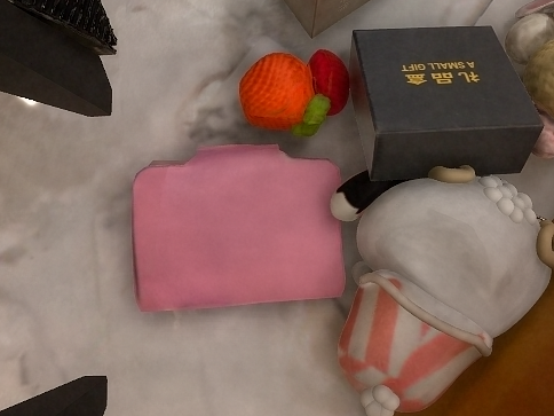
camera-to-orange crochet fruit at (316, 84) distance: 25 cm
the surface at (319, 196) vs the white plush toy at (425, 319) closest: the white plush toy at (425, 319)
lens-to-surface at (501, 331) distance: 22 cm
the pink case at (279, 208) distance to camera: 26 cm
